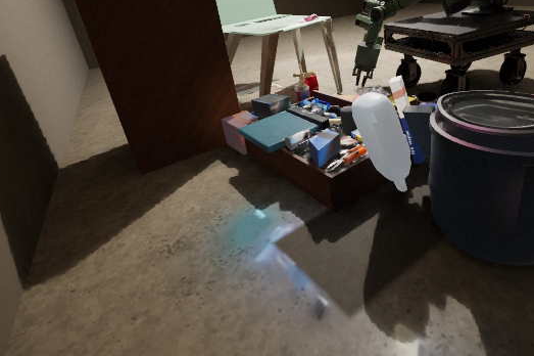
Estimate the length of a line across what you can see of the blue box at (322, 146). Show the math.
Real span ≈ 11.9 cm
Edges: (310, 156), (338, 133)
Span in the image = √((338 - 310)² + (156 - 133)²) = 36 px
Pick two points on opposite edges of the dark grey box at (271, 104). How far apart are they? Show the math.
Real span ≈ 16.8 cm
Edges: (253, 109), (289, 100)
Span in the image = √((289 - 253)² + (109 - 100)²) = 37 px
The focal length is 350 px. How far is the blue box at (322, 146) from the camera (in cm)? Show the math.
Distance = focal length · real span / span in the image = 350 · 11.9 / 36 = 115.7 cm
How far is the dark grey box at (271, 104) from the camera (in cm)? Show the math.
Distance = focal length · real span / span in the image = 350 · 16.8 / 37 = 158.9 cm
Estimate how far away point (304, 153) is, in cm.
118.8
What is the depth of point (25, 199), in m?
1.149
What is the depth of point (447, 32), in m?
1.535
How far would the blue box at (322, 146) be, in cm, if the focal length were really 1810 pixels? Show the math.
Distance = focal length · real span / span in the image = 1810 · 11.9 / 36 = 598.3 cm
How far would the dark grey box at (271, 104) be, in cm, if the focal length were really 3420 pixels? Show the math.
Distance = focal length · real span / span in the image = 3420 · 16.8 / 37 = 1552.9 cm
